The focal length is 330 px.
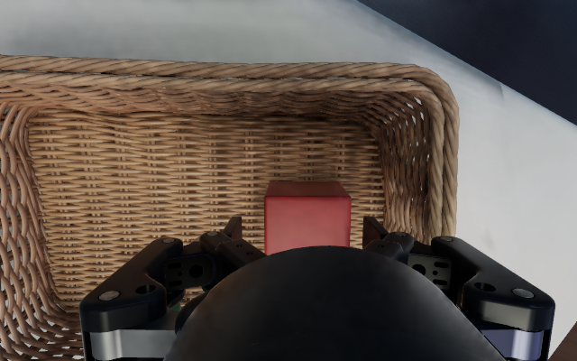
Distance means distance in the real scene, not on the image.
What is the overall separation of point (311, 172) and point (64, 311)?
0.706ft

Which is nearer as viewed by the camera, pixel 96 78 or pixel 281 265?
pixel 281 265

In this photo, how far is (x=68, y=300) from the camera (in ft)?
0.827

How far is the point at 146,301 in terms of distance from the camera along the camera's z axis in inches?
3.87

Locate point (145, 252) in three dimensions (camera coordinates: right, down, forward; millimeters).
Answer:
(-58, 29, 133)

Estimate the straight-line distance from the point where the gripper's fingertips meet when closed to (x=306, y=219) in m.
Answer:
0.021

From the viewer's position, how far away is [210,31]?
22.4 cm

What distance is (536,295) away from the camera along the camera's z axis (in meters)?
0.098

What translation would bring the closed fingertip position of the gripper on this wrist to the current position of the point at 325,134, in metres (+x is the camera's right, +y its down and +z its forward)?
(0.018, -0.062, 0.023)

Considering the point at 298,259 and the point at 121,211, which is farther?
the point at 121,211

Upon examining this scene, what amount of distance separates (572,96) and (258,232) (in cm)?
113.8

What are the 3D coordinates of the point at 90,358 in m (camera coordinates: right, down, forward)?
(-0.060, 0.054, 0.100)

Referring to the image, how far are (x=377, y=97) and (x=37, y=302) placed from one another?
274 mm

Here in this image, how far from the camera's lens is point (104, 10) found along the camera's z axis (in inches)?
8.75

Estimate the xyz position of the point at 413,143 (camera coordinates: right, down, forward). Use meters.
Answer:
(0.073, -0.021, 0.194)

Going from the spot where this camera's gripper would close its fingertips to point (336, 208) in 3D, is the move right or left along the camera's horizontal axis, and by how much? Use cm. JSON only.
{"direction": "right", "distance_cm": 1.9}

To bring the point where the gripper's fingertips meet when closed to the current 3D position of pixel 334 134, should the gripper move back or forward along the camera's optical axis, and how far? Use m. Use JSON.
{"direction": "forward", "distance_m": 0.021}

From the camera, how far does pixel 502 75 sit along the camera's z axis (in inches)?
37.18

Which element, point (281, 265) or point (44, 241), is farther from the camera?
point (44, 241)

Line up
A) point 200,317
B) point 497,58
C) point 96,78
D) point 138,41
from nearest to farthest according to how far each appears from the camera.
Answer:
point 200,317 → point 96,78 → point 138,41 → point 497,58

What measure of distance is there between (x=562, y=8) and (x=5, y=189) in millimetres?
1267

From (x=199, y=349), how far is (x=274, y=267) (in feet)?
0.069

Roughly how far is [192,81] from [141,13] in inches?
3.75

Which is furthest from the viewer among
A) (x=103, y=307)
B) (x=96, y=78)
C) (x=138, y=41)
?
(x=138, y=41)

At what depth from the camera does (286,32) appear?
224 mm

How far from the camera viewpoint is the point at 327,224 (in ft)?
0.614

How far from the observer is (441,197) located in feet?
0.575
